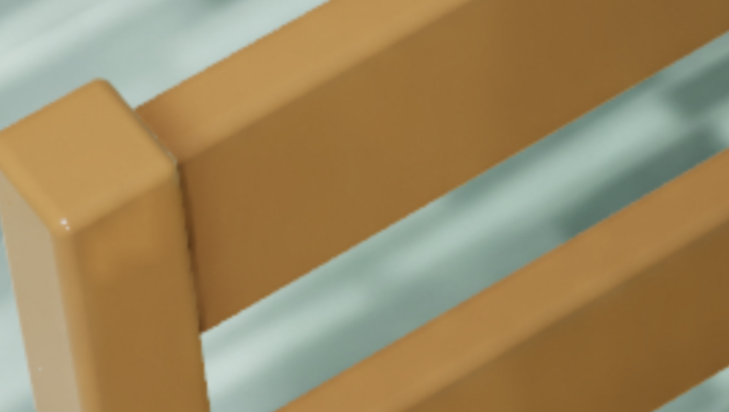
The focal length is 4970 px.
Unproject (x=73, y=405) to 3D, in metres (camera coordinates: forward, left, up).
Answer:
(1.120, 0.066, -0.045)

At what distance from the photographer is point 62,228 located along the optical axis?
1.060 meters

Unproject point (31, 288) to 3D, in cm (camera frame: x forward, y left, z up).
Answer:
(110.0, 7.4, -1.8)

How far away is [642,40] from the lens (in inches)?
45.66

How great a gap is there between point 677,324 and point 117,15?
90.0cm

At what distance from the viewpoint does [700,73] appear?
210.0 cm

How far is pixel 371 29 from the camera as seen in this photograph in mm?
1099

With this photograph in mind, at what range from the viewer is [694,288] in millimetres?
1254

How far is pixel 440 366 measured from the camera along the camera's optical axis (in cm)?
121.5

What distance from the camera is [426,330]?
122.1cm

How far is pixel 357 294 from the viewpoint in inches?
80.32

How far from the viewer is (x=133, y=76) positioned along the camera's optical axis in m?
2.115

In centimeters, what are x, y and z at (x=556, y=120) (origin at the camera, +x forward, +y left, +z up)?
(116.2, -4.5, 2.0)
